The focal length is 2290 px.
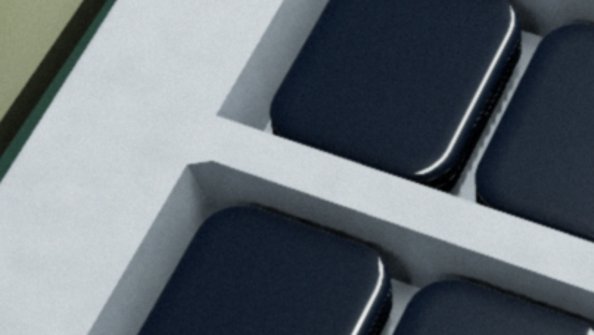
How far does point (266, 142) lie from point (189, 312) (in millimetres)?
36

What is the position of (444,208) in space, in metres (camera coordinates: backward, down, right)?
(-0.411, 0.007, 0.026)

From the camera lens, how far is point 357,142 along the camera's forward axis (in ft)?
1.400

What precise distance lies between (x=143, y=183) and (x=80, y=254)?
0.018 metres

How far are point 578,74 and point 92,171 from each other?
9.3 cm

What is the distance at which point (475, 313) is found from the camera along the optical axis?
15.89 inches

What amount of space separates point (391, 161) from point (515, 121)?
2.5 centimetres

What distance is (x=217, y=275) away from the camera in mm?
412

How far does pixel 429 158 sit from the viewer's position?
0.423m

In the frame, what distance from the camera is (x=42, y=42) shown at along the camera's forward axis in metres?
0.459

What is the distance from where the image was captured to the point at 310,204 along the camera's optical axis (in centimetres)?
41.7

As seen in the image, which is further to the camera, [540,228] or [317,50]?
[317,50]

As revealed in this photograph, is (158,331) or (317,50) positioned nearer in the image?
(158,331)

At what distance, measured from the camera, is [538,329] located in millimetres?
401

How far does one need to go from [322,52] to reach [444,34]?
0.024 metres

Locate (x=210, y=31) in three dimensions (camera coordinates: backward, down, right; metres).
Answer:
(-0.439, -0.026, -0.017)

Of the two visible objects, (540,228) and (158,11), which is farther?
(158,11)

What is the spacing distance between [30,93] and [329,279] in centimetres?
8.2

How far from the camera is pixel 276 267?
1.353ft

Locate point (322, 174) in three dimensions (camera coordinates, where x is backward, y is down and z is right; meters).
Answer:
(-0.418, 0.001, 0.005)

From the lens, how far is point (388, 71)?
0.436m
